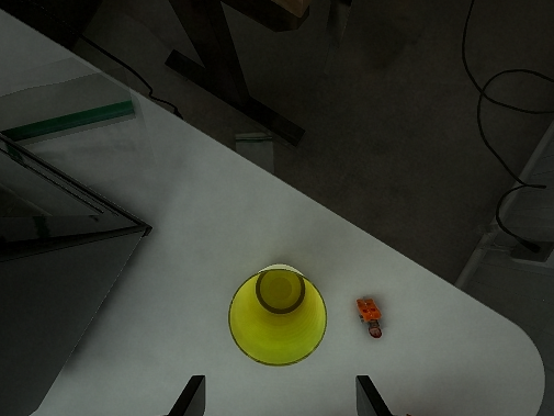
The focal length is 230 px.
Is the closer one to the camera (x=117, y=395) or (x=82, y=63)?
(x=117, y=395)

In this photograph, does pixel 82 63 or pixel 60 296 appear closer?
pixel 60 296

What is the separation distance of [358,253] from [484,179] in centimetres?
109.0

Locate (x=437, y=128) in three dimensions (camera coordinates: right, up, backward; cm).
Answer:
(68.8, 32.8, -101.4)

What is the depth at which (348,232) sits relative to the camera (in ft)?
0.86

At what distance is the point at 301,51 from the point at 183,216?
1072mm

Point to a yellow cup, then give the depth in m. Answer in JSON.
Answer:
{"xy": [275, 328], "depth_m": 0.224}

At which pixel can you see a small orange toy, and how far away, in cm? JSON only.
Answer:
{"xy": [374, 329], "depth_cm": 24.2}

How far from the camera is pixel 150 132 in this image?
0.28 meters

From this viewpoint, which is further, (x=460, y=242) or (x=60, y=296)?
(x=460, y=242)

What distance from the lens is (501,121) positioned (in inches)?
39.55

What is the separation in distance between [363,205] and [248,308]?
34.62 inches

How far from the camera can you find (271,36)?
1.08m

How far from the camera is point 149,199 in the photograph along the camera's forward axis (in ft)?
0.90

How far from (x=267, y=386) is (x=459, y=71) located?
135.8cm

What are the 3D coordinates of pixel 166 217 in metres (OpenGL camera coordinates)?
(-0.128, -0.014, -0.272)

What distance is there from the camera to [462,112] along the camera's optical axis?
1.01 m

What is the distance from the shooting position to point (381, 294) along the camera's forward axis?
0.25 meters

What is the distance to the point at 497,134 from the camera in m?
1.00
